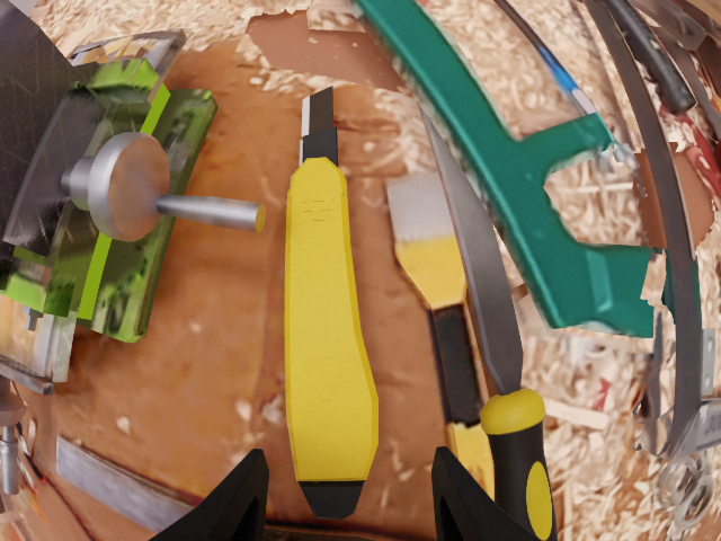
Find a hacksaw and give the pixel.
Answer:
(459,100)

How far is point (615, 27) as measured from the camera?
0.161 metres

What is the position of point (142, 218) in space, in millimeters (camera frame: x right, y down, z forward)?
(-72, -17, 102)

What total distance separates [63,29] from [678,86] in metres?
0.490

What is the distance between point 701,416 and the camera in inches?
4.36

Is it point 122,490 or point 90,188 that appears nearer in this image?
point 90,188

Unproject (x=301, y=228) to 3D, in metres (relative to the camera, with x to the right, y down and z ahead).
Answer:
(-0.023, -0.016, 0.134)

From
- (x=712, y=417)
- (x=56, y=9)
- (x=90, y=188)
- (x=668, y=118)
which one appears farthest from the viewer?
(x=56, y=9)

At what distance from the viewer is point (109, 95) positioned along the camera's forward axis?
10.2 cm

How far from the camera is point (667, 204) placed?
0.430ft

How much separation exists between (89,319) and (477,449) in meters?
0.178

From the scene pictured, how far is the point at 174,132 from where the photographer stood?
15.3 cm

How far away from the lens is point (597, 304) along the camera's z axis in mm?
126

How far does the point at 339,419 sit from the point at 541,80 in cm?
19.2

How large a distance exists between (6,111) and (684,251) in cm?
28.2

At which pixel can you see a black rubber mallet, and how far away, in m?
(634, 32), 0.158 m

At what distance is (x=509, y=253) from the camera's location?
0.453 ft

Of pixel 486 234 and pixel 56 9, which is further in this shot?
pixel 56 9

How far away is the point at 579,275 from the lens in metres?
0.128
